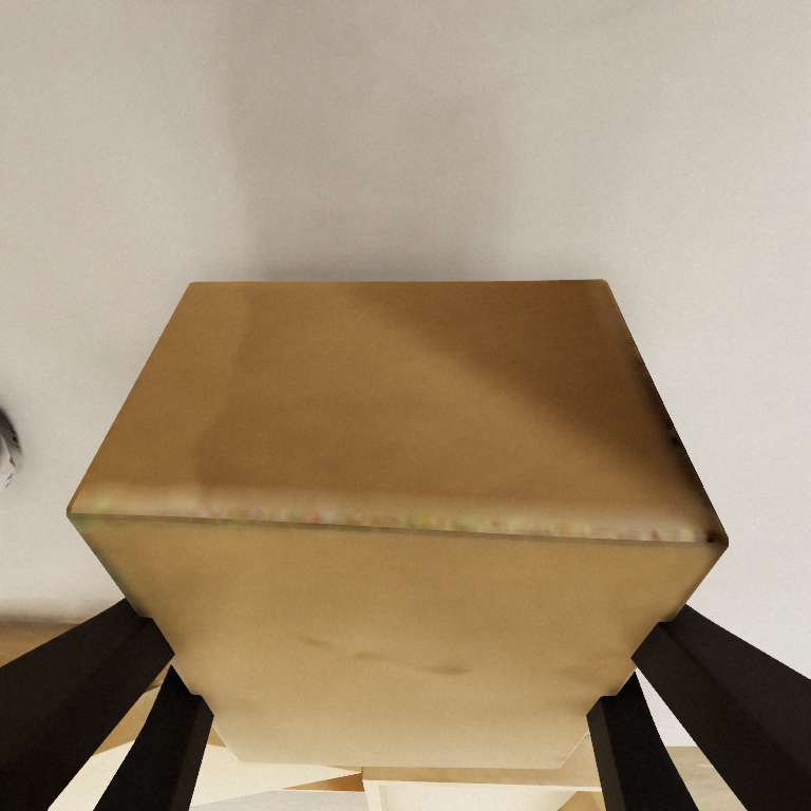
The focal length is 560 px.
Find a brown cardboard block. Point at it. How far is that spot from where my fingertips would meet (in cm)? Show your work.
Where the fingertips would meet: at (403, 554), depth ≈ 11.3 cm
Brown cardboard block: at (390, 523), depth ≈ 6.1 cm
Ahead = object depth − fingertip depth = 6.1 − 11.3 = -5.2 cm
Right of the fingertips ≈ -0.1 cm
Down from the fingertips ≈ -1.7 cm
Total distance = √(ahead² + right² + down²) = √((-5.2)² + (-0.1)² + (-1.7)²) = 5.5 cm
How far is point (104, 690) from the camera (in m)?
0.065
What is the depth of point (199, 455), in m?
0.066
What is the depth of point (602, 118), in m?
0.092
